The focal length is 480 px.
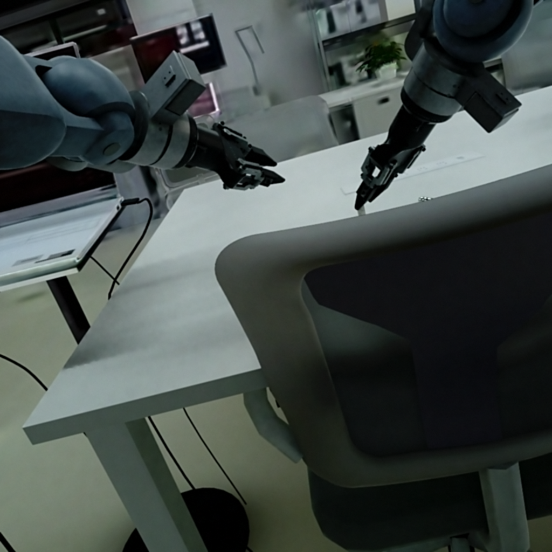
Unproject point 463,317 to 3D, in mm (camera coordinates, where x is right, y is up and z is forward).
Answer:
(171, -37, 436)

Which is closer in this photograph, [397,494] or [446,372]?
[446,372]

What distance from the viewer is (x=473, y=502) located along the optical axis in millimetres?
605

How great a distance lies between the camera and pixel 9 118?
346mm

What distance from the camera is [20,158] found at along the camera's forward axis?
391mm

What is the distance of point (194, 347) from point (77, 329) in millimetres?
480

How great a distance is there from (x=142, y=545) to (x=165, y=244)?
0.789 metres

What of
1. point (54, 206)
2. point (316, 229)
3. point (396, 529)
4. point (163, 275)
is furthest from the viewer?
point (163, 275)

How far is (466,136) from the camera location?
120.1 centimetres

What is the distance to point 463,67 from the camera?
533 mm

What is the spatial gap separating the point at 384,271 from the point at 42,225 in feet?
1.891

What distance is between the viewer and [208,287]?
741 millimetres

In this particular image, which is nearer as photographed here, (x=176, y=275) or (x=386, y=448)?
(x=386, y=448)

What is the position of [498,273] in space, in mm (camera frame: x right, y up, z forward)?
(186, 2, 401)

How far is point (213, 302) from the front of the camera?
0.683 m

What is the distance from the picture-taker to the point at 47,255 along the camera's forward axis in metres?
0.600

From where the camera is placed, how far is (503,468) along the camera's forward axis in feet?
1.671

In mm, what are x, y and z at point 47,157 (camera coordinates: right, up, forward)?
(-229, 119, 482)

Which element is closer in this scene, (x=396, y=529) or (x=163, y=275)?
(x=396, y=529)

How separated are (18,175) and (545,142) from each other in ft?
3.218

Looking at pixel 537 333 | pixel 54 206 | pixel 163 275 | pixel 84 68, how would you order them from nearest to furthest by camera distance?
pixel 84 68 → pixel 537 333 → pixel 54 206 → pixel 163 275

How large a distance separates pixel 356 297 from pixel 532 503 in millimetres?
414

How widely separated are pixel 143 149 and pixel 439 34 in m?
0.330
